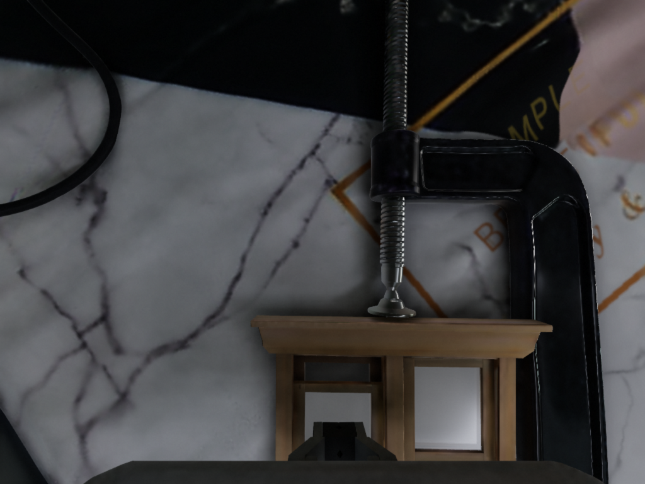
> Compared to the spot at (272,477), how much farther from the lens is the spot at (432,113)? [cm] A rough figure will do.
8
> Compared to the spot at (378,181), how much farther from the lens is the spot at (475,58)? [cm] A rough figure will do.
3
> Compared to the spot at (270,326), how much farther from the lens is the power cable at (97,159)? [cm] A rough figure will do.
3
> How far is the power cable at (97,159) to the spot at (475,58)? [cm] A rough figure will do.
26
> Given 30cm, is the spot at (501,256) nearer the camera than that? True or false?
True.
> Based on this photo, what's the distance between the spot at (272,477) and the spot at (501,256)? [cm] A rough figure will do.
17
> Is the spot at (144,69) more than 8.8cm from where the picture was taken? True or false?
True.
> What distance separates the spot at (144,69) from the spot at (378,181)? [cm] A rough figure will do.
17
